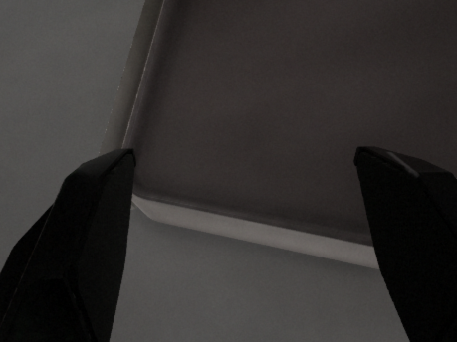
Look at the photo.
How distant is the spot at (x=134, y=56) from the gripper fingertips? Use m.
0.107

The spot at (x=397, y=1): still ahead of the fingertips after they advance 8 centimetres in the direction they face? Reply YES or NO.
YES

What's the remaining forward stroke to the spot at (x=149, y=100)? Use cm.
6.7

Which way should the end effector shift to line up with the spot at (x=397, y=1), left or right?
right

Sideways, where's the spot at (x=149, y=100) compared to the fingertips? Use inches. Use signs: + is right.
-1.5

